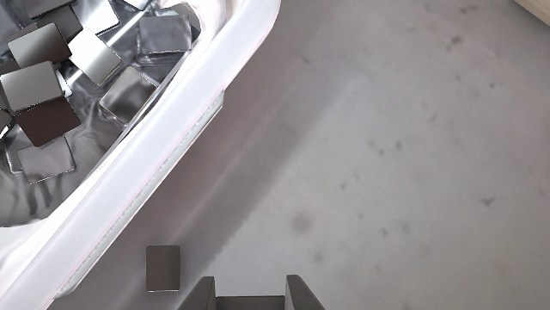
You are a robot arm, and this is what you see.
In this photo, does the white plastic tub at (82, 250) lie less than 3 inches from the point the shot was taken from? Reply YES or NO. NO
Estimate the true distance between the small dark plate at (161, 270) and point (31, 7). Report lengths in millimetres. I get 113 millimetres.
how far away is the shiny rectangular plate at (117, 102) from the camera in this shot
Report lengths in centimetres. The depth is 16.8 centimetres.
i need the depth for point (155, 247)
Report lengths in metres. 0.181 metres or so.
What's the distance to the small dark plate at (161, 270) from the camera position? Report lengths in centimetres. I'd estimate 18.1 centimetres.
